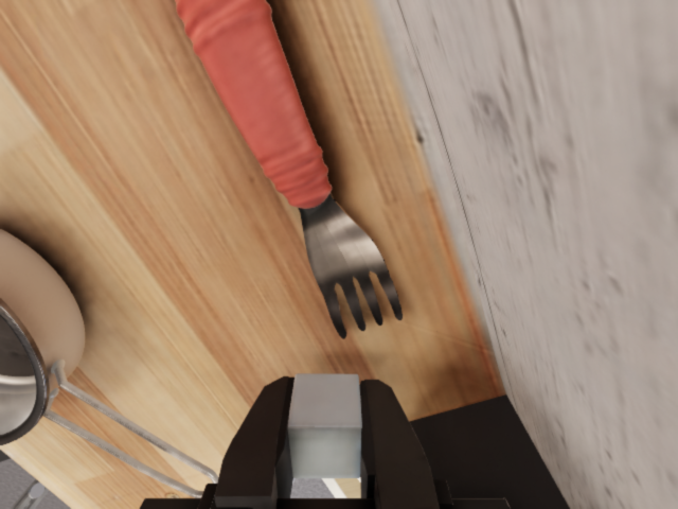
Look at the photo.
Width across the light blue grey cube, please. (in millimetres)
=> 23 millimeters.
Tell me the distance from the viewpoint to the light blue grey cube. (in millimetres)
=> 111 millimeters.
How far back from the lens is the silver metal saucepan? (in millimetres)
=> 111 millimeters.
